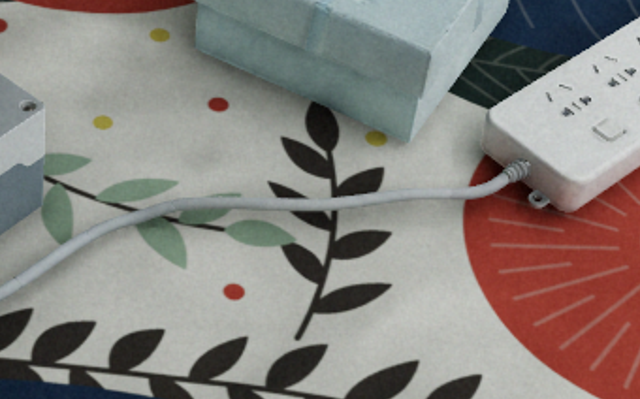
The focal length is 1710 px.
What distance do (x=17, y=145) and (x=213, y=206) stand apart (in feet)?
0.37

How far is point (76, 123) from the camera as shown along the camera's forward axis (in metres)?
0.96

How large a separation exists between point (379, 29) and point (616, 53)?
16.3 centimetres

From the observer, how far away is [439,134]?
3.254 ft

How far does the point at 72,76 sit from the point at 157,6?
3.23 inches

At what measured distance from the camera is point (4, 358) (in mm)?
842

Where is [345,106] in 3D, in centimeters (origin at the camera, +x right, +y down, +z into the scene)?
(1.5, -5.4, 98.6)

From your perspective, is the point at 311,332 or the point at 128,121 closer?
the point at 311,332

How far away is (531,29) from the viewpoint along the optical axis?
106.8 centimetres

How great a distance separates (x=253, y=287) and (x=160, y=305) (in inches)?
1.98

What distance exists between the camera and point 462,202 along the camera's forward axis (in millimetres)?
955

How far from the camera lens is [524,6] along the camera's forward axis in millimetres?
1083

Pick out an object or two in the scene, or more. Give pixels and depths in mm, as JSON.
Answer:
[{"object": "light blue gift box", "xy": [383, 106], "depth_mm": 972}, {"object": "power strip cable", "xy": [384, 198], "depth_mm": 926}]

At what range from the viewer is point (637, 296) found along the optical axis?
3.024ft

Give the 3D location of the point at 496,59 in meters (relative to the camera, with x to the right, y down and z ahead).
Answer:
(0.107, -0.086, 1.044)

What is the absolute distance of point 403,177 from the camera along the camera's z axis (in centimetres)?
96.4
